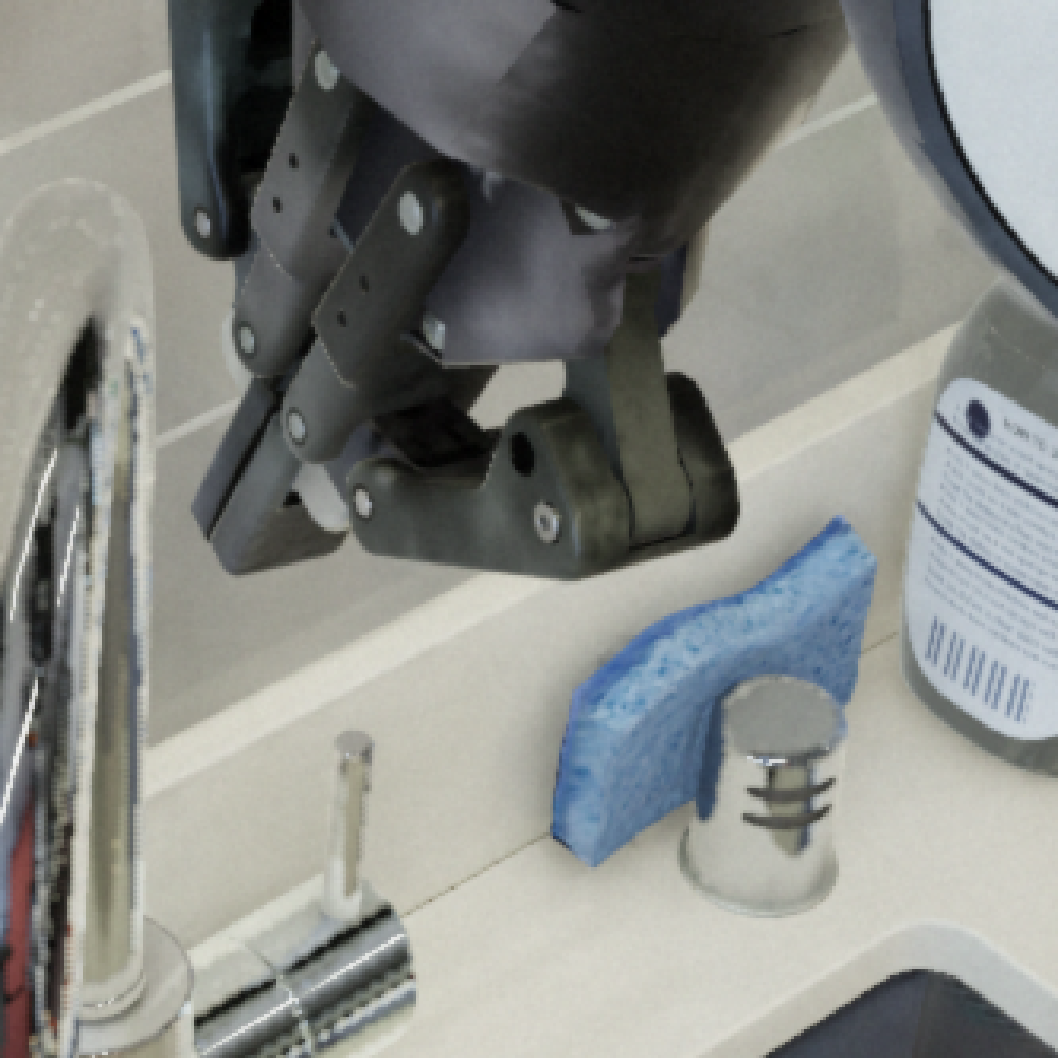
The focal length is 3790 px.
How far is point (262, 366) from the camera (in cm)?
55.7
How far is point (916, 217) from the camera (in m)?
1.092
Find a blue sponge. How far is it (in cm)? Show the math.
Position in the image: (611, 783)
Endpoints: (553, 791), (873, 584)
Span in the image = √((873 − 553)² + (791 − 584)²) = 381 px
True span ≈ 11.4 cm
Distance from the camera = focal length × true span ÷ span in the image = 3790 × 11.4 ÷ 381 = 113.4 cm
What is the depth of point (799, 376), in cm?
109.6
